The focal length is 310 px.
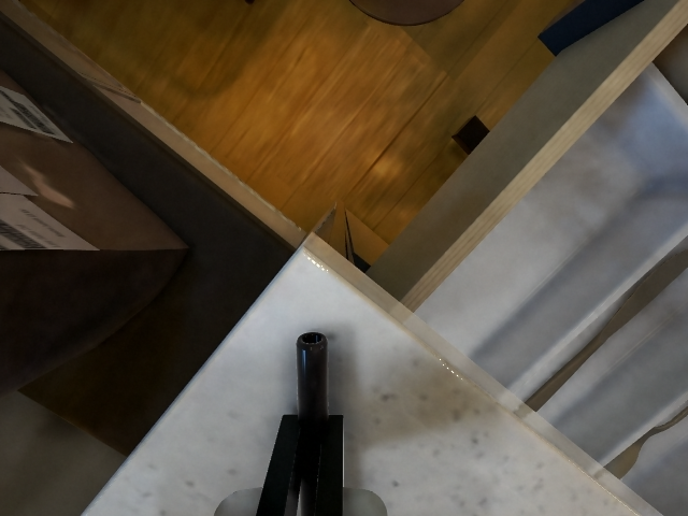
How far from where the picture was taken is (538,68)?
2.993ft

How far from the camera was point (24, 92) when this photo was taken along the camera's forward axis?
1.459 feet

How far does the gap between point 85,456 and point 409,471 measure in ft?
2.391

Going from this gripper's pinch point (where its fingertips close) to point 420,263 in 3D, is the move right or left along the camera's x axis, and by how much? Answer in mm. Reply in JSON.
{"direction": "right", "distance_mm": 59}

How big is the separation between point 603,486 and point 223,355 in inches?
6.40

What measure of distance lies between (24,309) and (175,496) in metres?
0.221

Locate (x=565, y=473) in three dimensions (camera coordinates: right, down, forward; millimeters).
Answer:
(89, 87, 123)

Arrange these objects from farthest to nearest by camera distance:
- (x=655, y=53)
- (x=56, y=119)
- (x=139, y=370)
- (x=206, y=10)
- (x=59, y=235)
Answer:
(x=206, y=10), (x=139, y=370), (x=56, y=119), (x=59, y=235), (x=655, y=53)

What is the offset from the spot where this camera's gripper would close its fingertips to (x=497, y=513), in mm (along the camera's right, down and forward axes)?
(75, 40, 14)

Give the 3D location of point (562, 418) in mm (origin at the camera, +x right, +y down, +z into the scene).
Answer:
(217, 159, 304)

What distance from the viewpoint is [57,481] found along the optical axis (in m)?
0.516

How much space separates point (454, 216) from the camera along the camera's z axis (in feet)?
0.650

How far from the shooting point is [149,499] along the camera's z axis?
0.124 meters

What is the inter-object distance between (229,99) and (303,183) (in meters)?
0.326

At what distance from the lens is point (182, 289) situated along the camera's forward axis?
1.725 feet

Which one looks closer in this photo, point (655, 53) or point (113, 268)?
point (655, 53)

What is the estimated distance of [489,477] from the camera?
12.3 cm

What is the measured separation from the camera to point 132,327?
21.32 inches

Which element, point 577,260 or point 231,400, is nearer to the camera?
point 231,400

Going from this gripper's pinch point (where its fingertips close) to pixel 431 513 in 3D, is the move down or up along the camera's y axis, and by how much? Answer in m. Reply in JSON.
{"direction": "down", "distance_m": 0.039}

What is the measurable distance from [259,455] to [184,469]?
0.031 meters

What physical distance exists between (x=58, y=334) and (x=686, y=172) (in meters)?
0.549

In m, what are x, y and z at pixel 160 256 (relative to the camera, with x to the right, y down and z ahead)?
(-0.255, -0.002, 0.428)

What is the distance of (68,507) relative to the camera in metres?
0.500

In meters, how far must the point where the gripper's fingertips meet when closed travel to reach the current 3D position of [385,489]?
0.040

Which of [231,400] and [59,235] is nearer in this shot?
[231,400]

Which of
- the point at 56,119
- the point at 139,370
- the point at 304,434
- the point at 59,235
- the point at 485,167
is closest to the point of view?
the point at 304,434
